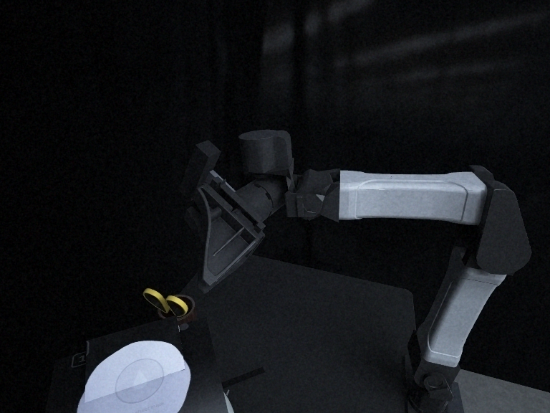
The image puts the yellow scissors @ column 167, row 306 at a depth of 65.8 centimeters.
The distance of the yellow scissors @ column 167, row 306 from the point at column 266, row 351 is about 23.9 centimeters.
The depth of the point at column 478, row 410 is 145.4 centimeters.
